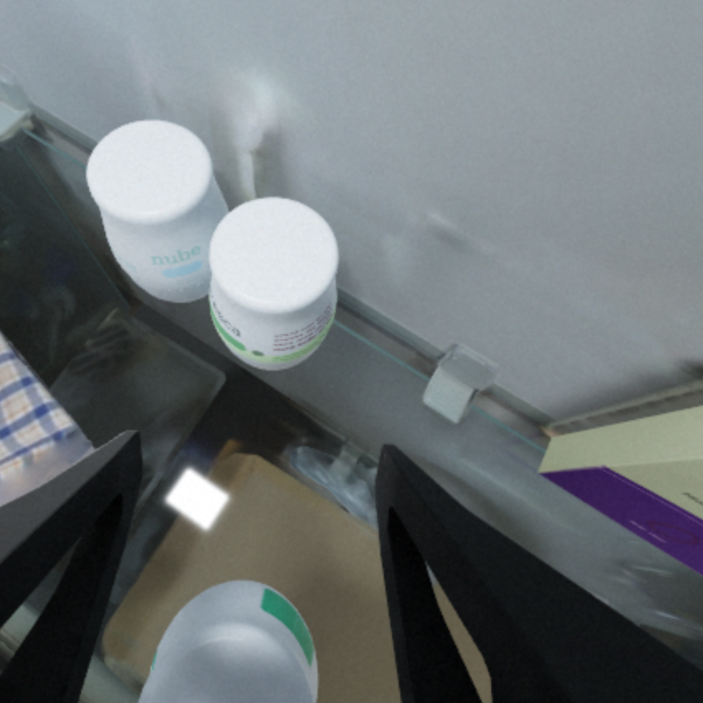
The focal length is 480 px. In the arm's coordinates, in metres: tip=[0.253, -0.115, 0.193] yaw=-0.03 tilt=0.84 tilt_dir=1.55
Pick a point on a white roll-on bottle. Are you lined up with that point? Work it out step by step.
White roll-on bottle: at (250, 310)
Spot straight below the gripper: (264, 480)
Offset right in the image ≈ -0.009 m
Offset up in the image ≈ 0.051 m
Image right, in the arm's axes = (cos(yaw), sin(yaw)) = (cos(-0.03), sin(-0.03)) = (1.000, -0.030)
Image up, in the arm's axes = (-sin(yaw), cos(yaw)) = (0.030, 1.000)
Move = offset right × image right + offset up × image up = -0.009 × (1.000, -0.030) + 0.051 × (0.030, 1.000) = (-0.007, 0.051) m
Goal = tip + move = (0.253, -0.115) + (-0.007, 0.051) = (0.246, -0.064) m
Distance to move = √((-0.007)² + 0.051²) = 0.051 m
Lined up (within 0.02 m)? 0.051 ≥ 0.02, so no
